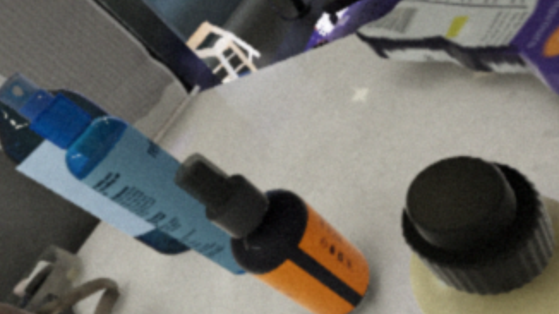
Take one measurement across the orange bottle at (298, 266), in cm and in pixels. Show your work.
Physical size: about 4.4 cm
Endpoints: (279, 293), (330, 223)
Size in pixels = sqrt((330 - 279)^2 + (293 - 223)^2) = 87 px
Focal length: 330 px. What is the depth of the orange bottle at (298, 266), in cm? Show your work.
Distance = focal length * physical size / size in pixels = 330 * 4.4 / 87 = 16.7 cm
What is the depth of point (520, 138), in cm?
18.7
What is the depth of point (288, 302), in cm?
22.5
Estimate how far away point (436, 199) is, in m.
0.067
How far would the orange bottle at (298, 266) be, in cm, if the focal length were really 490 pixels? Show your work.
Distance = focal length * physical size / size in pixels = 490 * 4.4 / 87 = 24.8 cm
